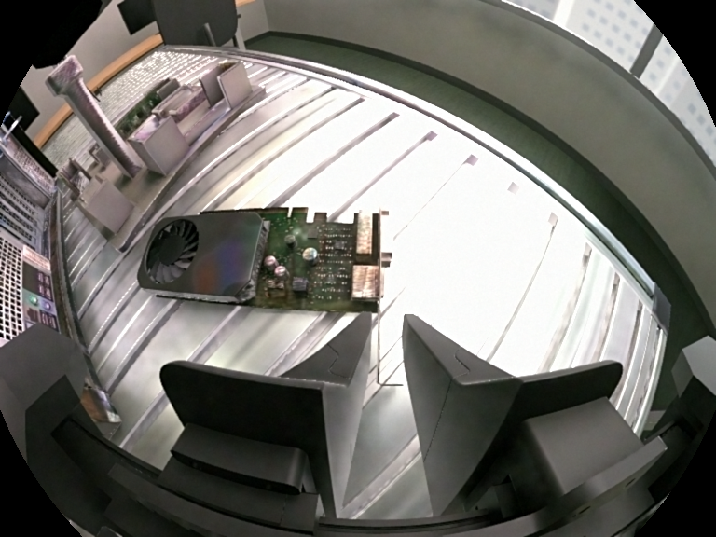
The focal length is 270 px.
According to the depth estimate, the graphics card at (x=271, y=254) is 15 cm from the camera.
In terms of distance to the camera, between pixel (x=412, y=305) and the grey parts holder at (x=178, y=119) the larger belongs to the grey parts holder at (x=178, y=119).
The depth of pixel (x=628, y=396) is 11 cm.
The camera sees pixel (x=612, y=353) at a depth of 12 cm.
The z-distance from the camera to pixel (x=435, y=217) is 16 cm.
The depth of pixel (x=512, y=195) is 19 cm.
